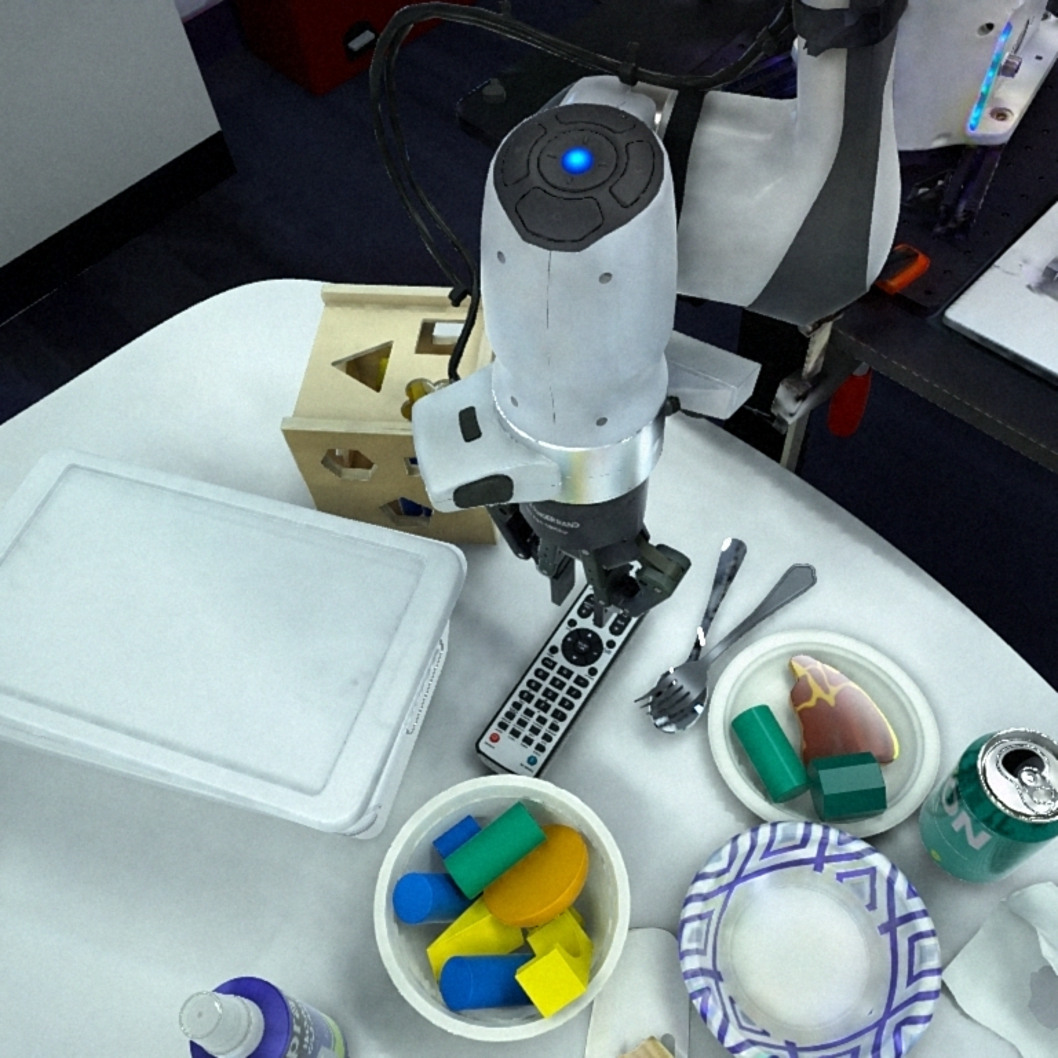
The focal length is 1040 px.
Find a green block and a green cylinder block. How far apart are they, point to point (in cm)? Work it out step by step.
Green block: at (515, 839), depth ≈ 63.8 cm
Green cylinder block: at (762, 745), depth ≈ 69.1 cm
Offset across the image ≈ 17.0 cm
Depth offset = 69.1 - 63.8 = 5.3 cm
Distance = sqrt(offset across the image^2 + depth offset^2) = sqrt(17.0^2 + 5.3^2) = 17.8 cm
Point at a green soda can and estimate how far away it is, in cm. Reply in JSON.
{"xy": [984, 802], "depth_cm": 57.7}
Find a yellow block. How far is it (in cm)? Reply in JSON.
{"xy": [558, 988], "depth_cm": 58.0}
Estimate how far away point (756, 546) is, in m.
0.807
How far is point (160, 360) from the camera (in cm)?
95.8
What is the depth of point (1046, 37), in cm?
80.9
